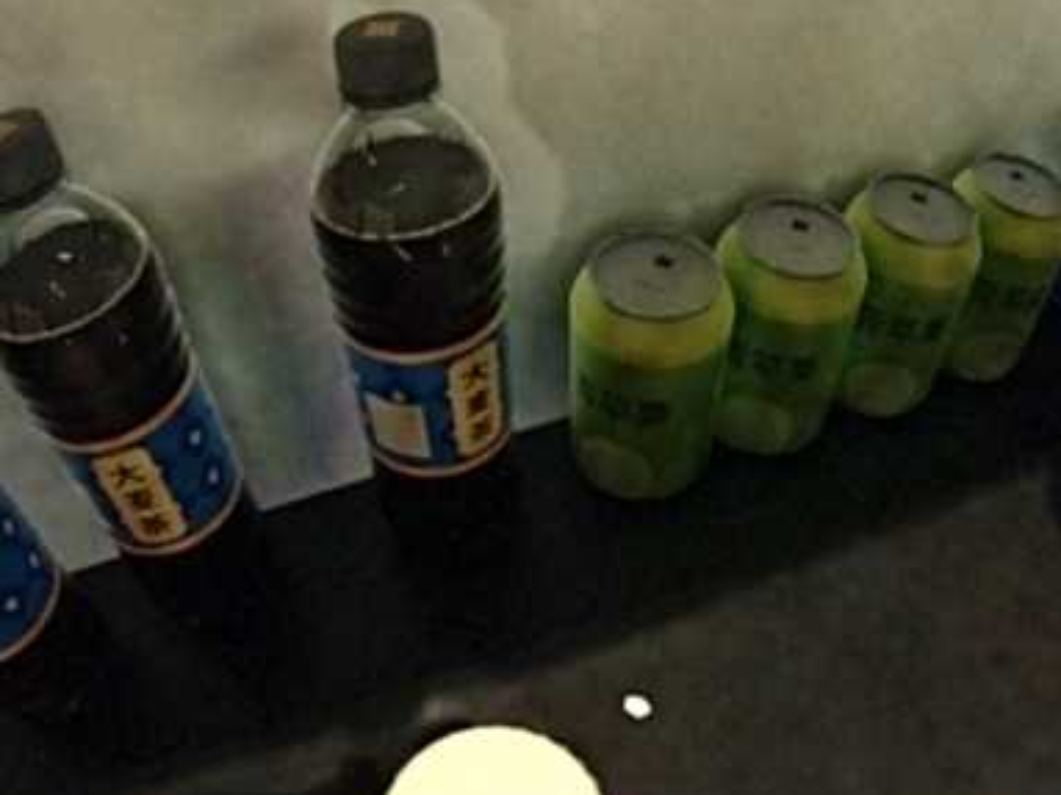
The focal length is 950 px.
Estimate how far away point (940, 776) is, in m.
0.35
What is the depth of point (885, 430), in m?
0.46
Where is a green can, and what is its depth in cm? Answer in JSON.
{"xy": [652, 358], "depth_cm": 35.4}
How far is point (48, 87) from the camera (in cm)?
25.1
